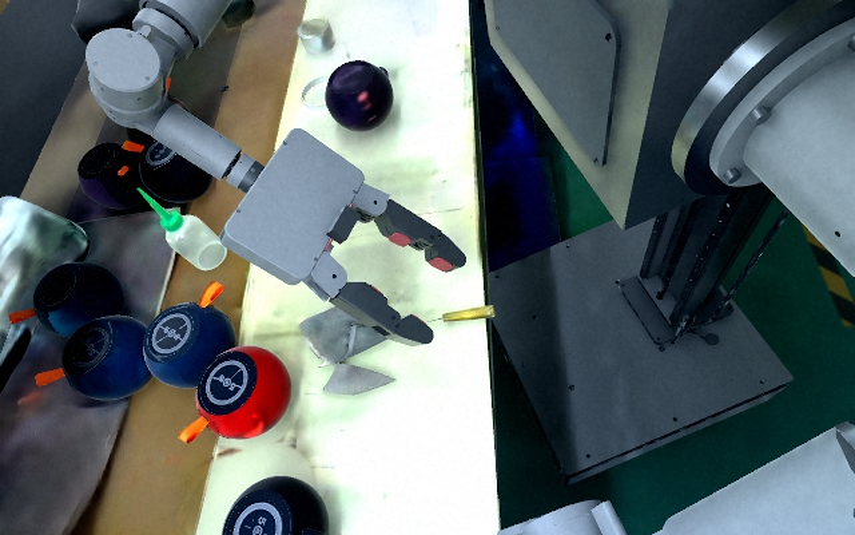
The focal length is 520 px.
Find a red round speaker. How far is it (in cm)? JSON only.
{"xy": [225, 404], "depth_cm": 69.7}
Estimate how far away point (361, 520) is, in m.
0.681
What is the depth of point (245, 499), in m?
0.628
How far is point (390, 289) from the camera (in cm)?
84.0
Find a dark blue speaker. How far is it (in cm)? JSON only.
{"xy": [91, 360], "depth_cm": 76.6}
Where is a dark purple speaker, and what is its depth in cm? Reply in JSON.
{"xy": [366, 88], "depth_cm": 94.3}
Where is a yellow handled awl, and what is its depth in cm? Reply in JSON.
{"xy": [469, 313], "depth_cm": 77.0}
